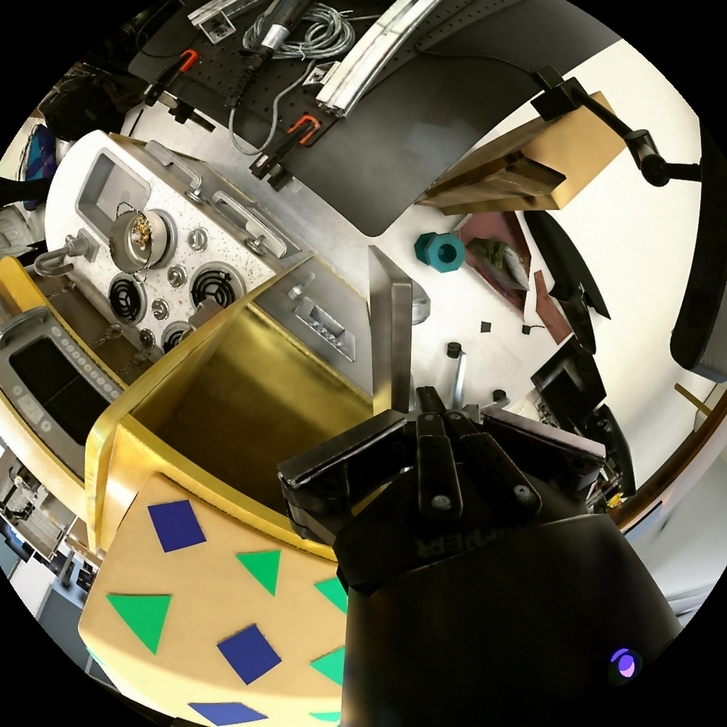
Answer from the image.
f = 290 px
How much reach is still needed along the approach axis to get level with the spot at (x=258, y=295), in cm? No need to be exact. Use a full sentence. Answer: Along where the gripper points, the separation between its tips and the spot at (x=258, y=295) is 25 centimetres.
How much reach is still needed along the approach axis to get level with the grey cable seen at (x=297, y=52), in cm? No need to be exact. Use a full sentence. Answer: Along where the gripper points, the separation between its tips and the grey cable seen at (x=297, y=52) is 16 centimetres.
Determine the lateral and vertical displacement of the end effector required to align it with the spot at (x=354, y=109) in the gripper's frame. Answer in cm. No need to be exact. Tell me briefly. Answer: The gripper should go 5 centimetres left and 31 centimetres up.
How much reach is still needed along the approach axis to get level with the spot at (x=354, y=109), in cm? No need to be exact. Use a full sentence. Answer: Along where the gripper points, the separation between its tips and the spot at (x=354, y=109) is 21 centimetres.
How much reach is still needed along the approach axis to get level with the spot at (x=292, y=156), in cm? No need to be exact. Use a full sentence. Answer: Along where the gripper points, the separation between its tips and the spot at (x=292, y=156) is 22 centimetres.
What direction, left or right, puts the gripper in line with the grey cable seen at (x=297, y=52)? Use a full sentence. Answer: In the photo, the grey cable seen at (x=297, y=52) is found to the left of the gripper.
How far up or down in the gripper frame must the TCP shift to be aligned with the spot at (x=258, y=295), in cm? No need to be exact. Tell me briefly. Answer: You'd move 5 centimetres up.
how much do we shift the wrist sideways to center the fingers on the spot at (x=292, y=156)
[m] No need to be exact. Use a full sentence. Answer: The off-center distance of the spot at (x=292, y=156) from the gripper centerline is 0.14 metres left.
